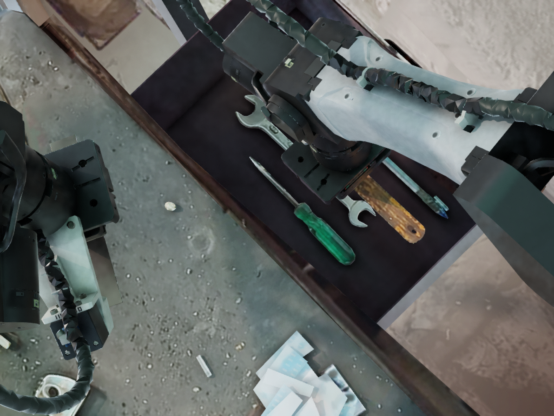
Estimate the camera's range to the spot at <536, 198>. Somewhere near 481 mm.
Looking at this photo, what's the depth of the paper strip near <285, 407>? Roughly 748 mm.
Give the depth of the spot at <382, 144> relative to the camera. Approximately 620 mm.
Find the depth of the green screwdriver near <323, 229>. Looks like 984 mm.
I want to know how far the spot at <289, 152> is from the rusty orange blade near <378, 199>. Estimated: 125 mm.
Check: the rusty orange blade near <378, 199> nearer than 600 mm to camera? no
